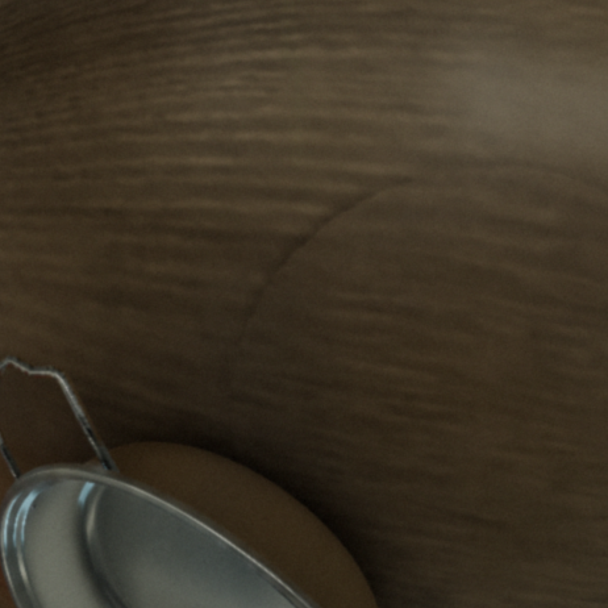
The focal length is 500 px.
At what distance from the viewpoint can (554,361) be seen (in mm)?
79

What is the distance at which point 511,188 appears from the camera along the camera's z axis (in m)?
0.077

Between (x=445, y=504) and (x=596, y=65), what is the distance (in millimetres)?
87

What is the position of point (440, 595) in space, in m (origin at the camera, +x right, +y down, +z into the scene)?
(0.028, 0.064, 0.093)

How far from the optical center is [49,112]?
11.0 centimetres

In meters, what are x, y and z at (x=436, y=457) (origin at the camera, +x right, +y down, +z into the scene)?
(0.025, 0.029, 0.089)

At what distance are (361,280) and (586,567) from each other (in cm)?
7.5

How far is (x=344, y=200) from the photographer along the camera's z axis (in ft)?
0.288

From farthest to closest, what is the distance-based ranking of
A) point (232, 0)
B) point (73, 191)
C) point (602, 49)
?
point (73, 191) → point (232, 0) → point (602, 49)

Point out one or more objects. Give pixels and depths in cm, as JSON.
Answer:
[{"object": "steel pot", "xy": [120, 570], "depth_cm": 12.5}]

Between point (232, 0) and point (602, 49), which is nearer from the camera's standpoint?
point (602, 49)

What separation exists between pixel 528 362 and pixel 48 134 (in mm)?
121

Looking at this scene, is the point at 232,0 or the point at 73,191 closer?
the point at 232,0

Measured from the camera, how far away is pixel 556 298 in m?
0.077

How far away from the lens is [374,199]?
8.6 cm

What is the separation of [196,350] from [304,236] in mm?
34

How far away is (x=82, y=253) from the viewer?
11.1 centimetres

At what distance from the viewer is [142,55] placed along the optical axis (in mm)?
99
